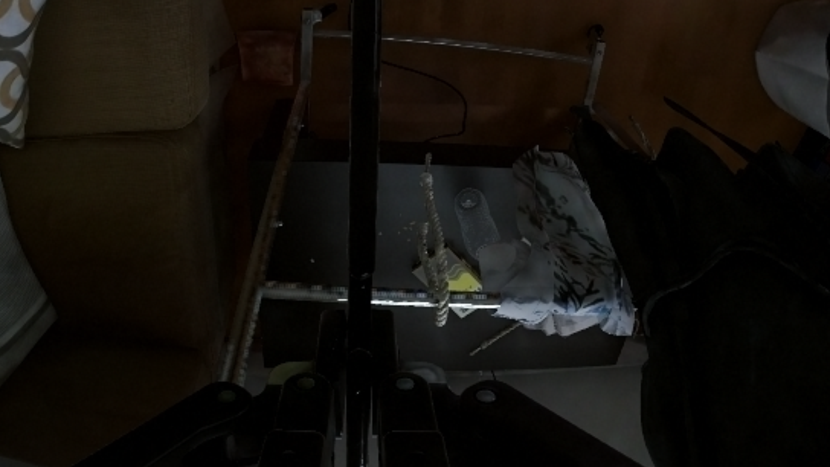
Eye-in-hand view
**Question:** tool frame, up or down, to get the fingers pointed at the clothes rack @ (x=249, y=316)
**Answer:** Move down.

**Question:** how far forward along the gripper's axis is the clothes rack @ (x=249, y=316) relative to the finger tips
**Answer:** 0.371m ahead.

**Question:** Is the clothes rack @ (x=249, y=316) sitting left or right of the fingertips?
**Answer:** Hmm, left.

